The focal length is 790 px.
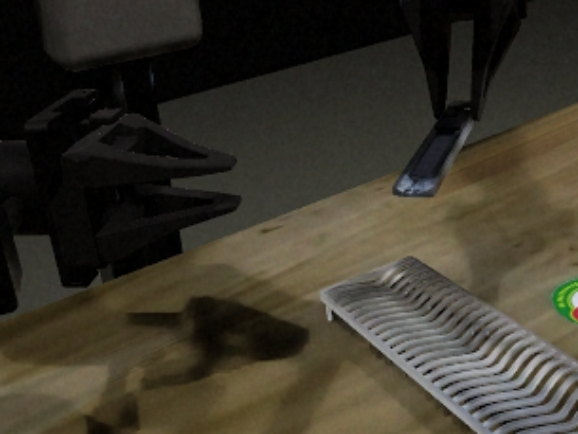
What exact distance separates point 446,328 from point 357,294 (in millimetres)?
82

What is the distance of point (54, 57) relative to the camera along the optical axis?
2.801ft

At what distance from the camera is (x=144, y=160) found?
428mm

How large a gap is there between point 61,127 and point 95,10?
424mm

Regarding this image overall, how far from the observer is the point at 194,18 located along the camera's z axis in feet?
2.901

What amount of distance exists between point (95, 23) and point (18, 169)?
0.428 metres

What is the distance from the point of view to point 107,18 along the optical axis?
0.838 m

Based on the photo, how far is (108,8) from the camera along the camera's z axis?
835mm

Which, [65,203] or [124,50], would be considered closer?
[65,203]

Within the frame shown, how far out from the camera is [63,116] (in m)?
0.450

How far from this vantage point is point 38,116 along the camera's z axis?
43.0 centimetres

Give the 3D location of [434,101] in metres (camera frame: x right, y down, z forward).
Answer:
(0.093, -0.073, 0.491)

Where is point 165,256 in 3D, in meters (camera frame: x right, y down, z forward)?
(-0.171, 0.054, 1.118)

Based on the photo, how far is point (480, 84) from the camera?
0.476 meters

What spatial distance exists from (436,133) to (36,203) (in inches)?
9.19

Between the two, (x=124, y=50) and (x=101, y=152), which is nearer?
(x=101, y=152)
